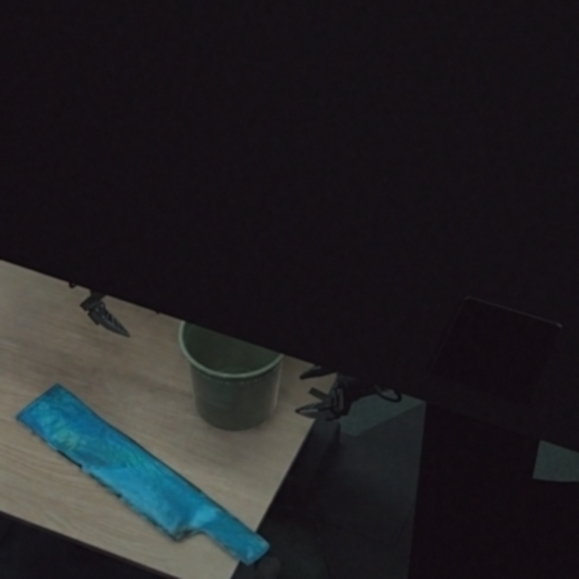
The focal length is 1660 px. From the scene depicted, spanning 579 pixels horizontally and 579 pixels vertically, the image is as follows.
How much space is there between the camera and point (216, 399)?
3.218m

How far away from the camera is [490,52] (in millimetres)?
1548

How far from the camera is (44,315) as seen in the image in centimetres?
349.6

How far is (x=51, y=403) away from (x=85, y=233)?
1999mm

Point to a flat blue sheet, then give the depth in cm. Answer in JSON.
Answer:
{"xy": [76, 425], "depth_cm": 329.0}

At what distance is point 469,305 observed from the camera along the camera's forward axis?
51.99 inches

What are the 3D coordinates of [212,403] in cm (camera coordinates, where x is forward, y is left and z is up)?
(323.5, 15.0, -22.1)

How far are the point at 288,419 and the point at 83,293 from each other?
0.549 m

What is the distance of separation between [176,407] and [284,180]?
76.89 inches

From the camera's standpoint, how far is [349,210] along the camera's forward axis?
4.584 feet

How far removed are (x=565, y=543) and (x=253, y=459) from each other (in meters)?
2.007

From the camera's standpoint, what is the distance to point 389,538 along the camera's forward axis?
3.781m

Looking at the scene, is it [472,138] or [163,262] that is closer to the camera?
[163,262]

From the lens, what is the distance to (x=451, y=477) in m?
1.352

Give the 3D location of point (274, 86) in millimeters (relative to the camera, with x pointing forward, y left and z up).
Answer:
(1506, 14, 184)

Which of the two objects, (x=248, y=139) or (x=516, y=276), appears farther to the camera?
(x=248, y=139)

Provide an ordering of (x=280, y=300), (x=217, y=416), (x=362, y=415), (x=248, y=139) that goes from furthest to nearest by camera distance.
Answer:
1. (x=362, y=415)
2. (x=217, y=416)
3. (x=248, y=139)
4. (x=280, y=300)

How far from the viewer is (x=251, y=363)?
3.386 m
